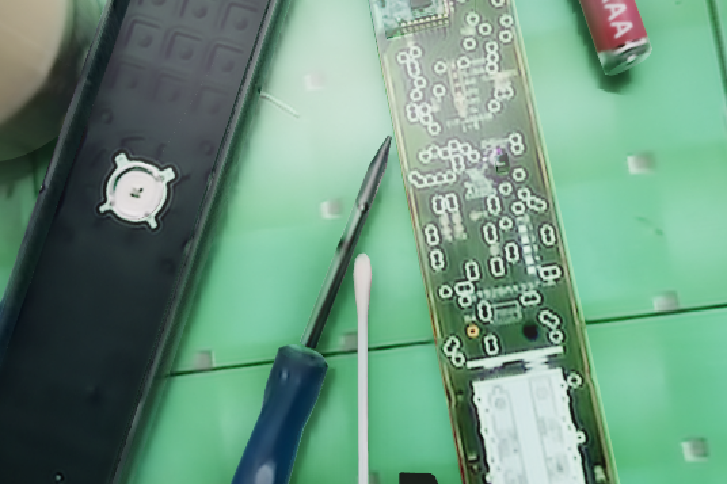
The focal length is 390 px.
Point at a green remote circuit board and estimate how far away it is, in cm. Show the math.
Position in the image: (460, 101)
Edge pixels: (409, 217), (554, 186)
Apparent size = √((554 - 409)² + (217 - 186)²) = 148 px
Actual size ≈ 3.7 cm
Distance from the camera = focal length × actual size / apparent size = 390 × 3.7 / 148 = 9.8 cm
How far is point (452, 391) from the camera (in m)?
0.10
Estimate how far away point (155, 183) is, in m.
0.10
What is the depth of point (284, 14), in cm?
10.7
